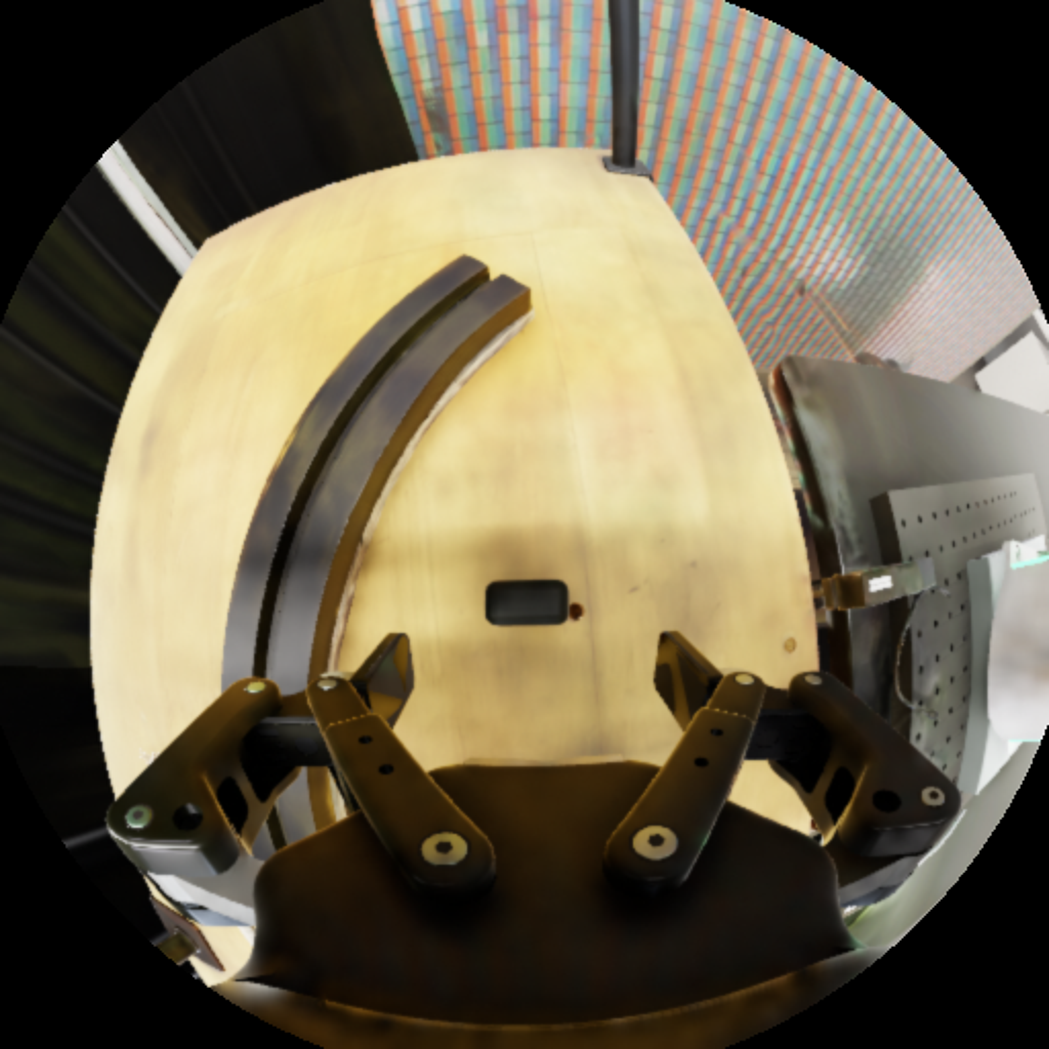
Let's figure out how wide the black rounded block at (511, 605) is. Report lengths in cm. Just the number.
1.5
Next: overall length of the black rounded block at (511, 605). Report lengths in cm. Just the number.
2.7
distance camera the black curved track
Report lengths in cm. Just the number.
16.9
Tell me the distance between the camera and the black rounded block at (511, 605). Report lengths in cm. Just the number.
12.4
